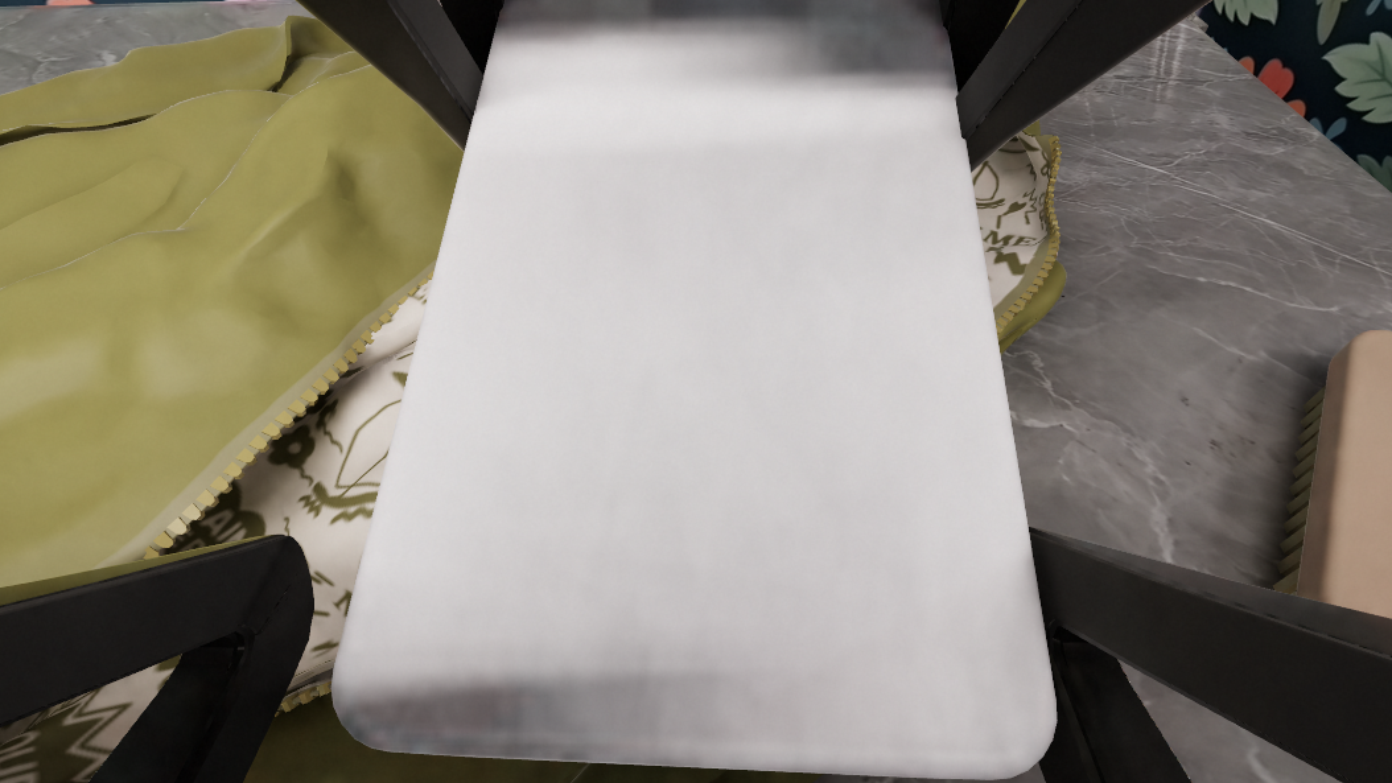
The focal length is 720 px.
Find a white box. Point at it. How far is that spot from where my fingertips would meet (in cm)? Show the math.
Where the fingertips would meet: pixel (654, 584), depth ≈ 9.4 cm
White box: pixel (687, 399), depth ≈ 9.4 cm
Ahead = object depth − fingertip depth = 9.4 − 9.4 = 0.0 cm
Right of the fingertips ≈ 0.4 cm
Down from the fingertips ≈ -2.4 cm
Straight-line distance = √(ahead² + right² + down²) = √(0.0² + 0.4² + (-2.4)²) = 2.4 cm
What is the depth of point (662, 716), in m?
0.08
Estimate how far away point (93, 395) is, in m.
0.20
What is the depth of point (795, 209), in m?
0.11
